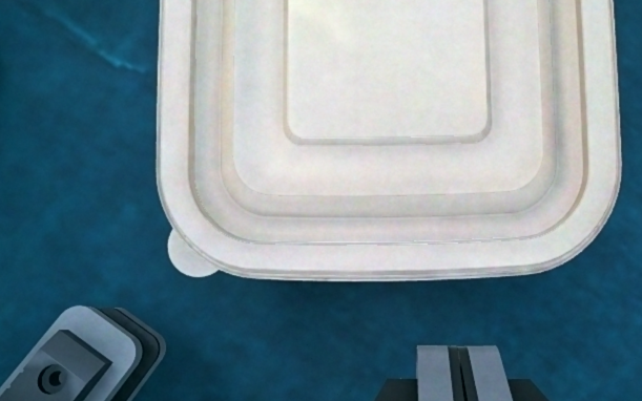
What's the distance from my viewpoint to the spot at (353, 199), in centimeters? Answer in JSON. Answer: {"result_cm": 15}
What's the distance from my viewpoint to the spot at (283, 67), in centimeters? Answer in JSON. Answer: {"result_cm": 16}
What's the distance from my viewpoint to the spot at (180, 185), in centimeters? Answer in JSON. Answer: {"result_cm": 16}
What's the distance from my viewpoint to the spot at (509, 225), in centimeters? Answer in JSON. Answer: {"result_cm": 15}
